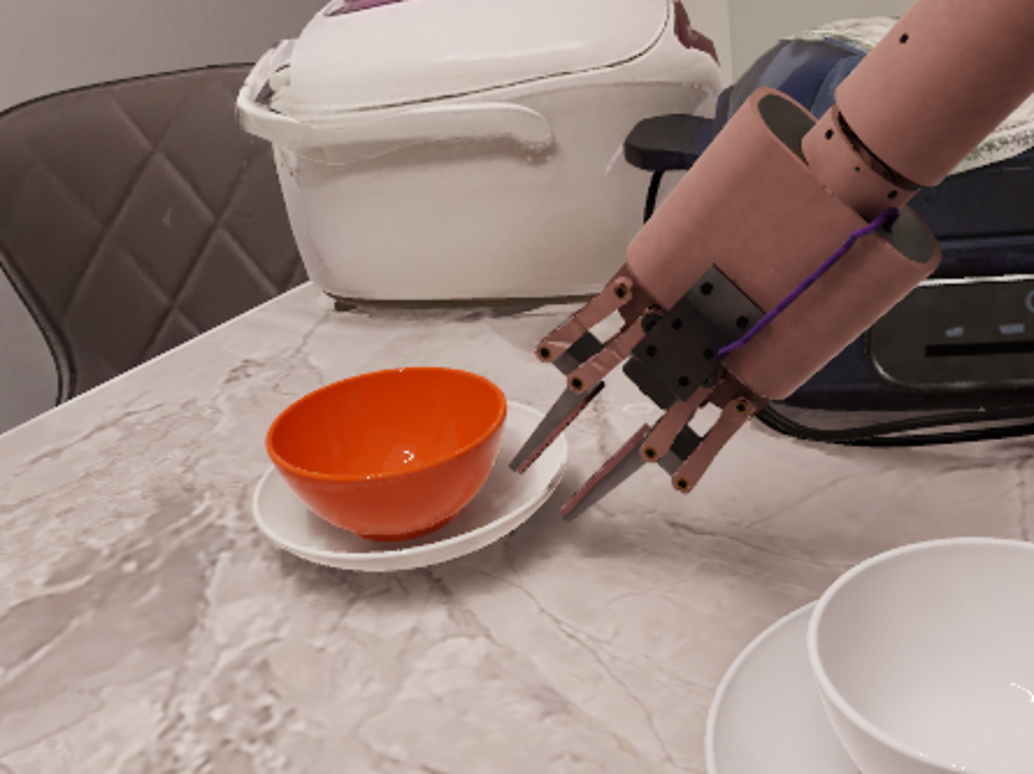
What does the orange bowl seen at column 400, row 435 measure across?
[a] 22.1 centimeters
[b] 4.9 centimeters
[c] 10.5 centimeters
c
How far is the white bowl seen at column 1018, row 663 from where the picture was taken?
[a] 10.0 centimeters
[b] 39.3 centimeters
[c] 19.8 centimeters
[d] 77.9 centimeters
b
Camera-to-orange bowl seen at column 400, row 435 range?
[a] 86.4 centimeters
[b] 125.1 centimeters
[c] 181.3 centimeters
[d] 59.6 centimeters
d
